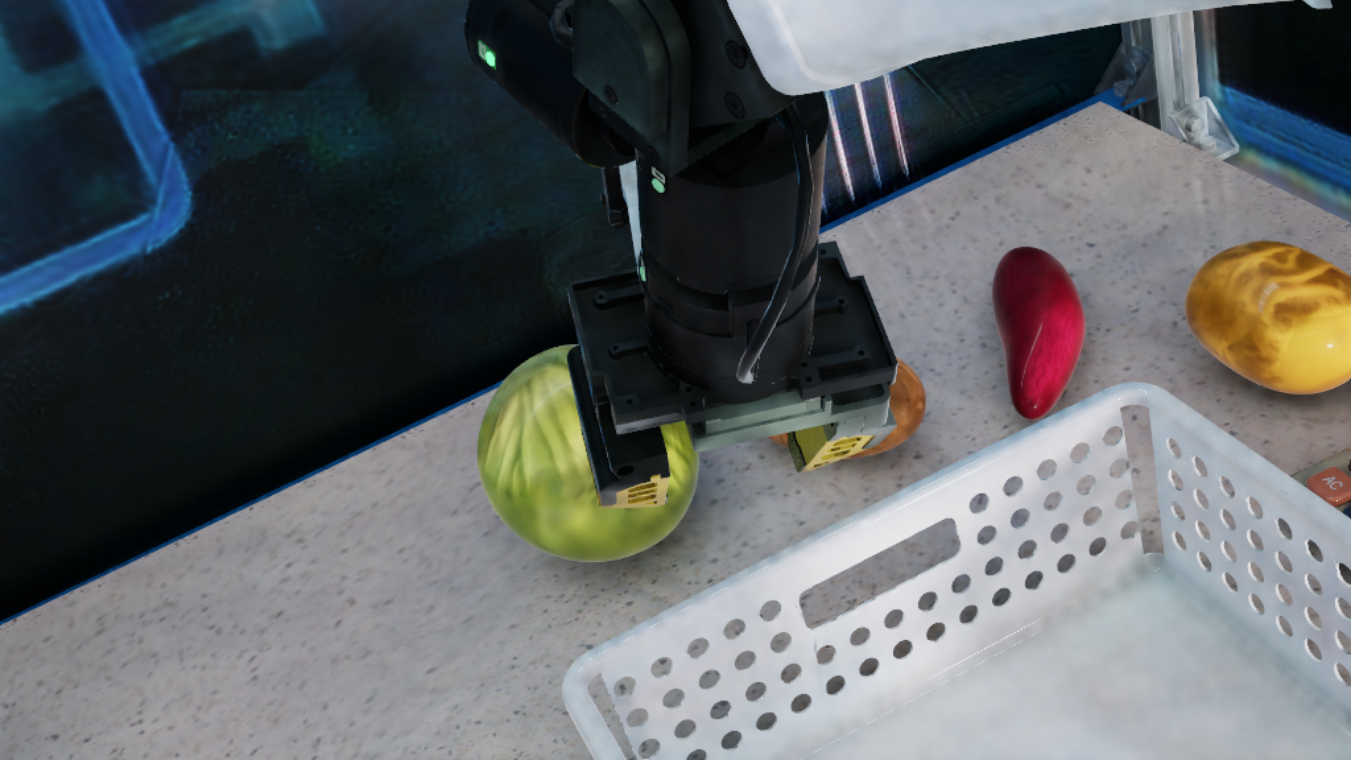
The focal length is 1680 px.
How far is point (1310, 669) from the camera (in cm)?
59.3
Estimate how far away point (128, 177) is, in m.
0.783
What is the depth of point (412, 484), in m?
0.846
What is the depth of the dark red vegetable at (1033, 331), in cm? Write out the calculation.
Real size ~ 4.0 cm
Edges: (1000, 338), (1085, 321)
Size in the image = sqrt((1085 - 1000)**2 + (338 - 321)**2) = 87 px
Distance = focal length * real size / size in the image = 1680 * 4.0 / 87 = 77.2 cm
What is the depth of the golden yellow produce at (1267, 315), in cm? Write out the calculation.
Real size ~ 6.6 cm
Edges: (1267, 240), (1267, 387)
Size in the image = 387 - 240 = 147 px
Distance = focal length * real size / size in the image = 1680 * 6.6 / 147 = 75.4 cm
